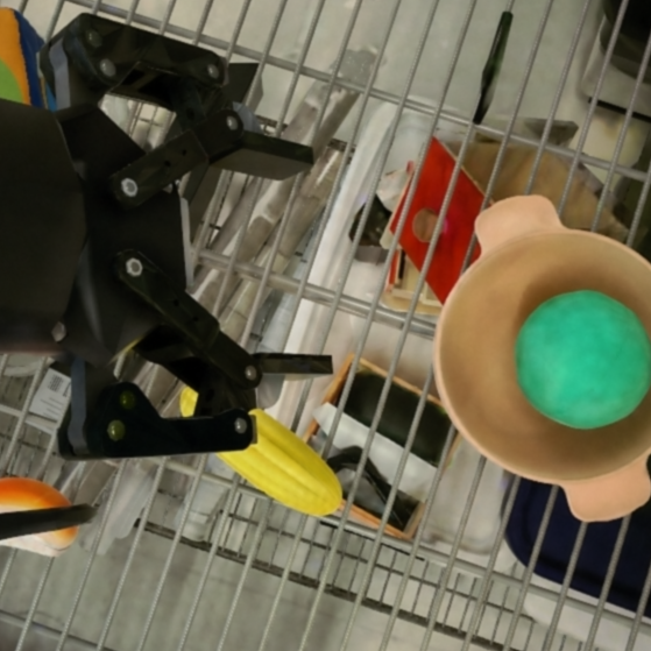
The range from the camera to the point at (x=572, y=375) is 38.0 centimeters.
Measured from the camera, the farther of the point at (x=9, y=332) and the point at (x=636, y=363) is the point at (x=636, y=363).
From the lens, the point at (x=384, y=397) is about 44.6 centimeters away.
